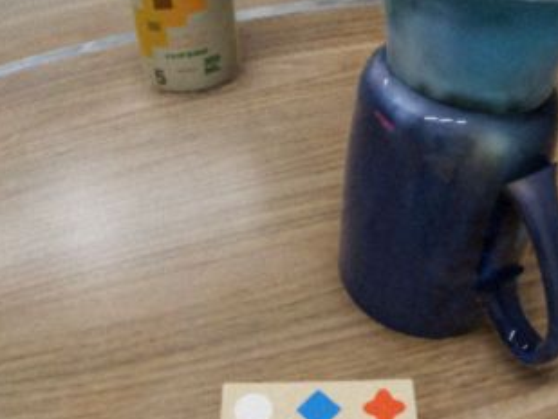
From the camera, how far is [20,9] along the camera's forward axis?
1.682 feet

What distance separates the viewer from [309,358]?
23.3 cm

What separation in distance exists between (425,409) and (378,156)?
0.101 meters

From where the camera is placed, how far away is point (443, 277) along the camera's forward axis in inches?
8.10

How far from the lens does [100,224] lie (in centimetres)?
29.5

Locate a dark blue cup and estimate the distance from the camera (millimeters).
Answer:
(403,186), 188 millimeters

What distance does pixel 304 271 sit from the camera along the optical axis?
265mm

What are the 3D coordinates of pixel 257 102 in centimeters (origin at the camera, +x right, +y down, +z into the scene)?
(-1.4, -6.8, 36.3)

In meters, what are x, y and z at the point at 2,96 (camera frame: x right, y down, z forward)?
(-0.205, -0.089, 0.398)

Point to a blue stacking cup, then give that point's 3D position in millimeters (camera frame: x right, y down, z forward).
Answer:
(522, 11), at (63, -53, 139)

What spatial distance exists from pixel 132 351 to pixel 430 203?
0.140 meters

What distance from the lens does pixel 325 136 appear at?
33.5cm

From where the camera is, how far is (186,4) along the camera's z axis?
327 mm

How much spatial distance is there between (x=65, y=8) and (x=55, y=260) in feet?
1.050

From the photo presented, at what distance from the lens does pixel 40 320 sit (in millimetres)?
253

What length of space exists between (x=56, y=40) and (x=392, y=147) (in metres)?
0.369
